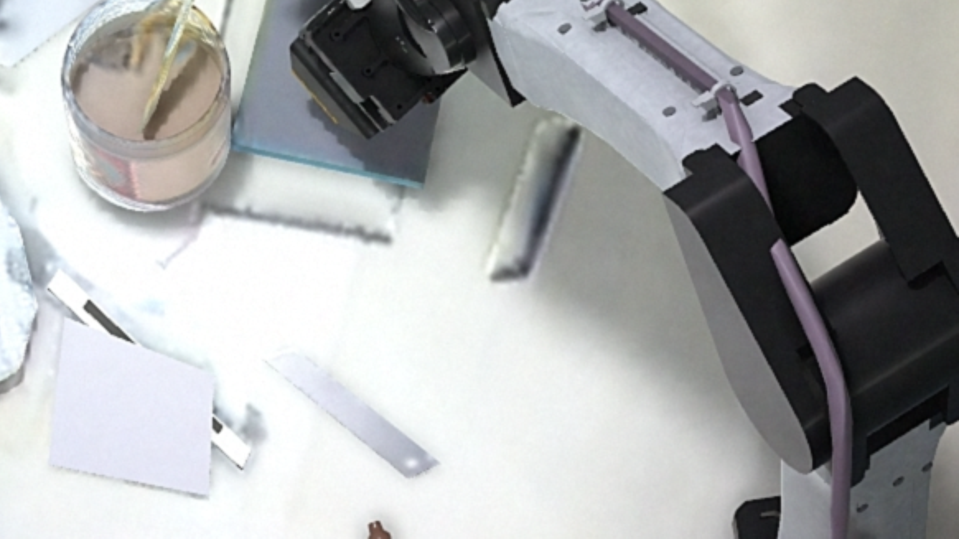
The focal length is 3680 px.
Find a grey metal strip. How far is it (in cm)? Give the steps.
Position in the image: (388, 444)
Edge pixels: (276, 352), (424, 471)
Size in pixels = sqrt((424 - 276)**2 + (471 - 352)**2) = 190 px
True size ~ 9.3 cm
Depth = focal length * true size / size in pixels = 3680 * 9.3 / 190 = 180.1 cm
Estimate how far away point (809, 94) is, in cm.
141.3
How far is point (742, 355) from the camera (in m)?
1.410
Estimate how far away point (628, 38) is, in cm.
148.7
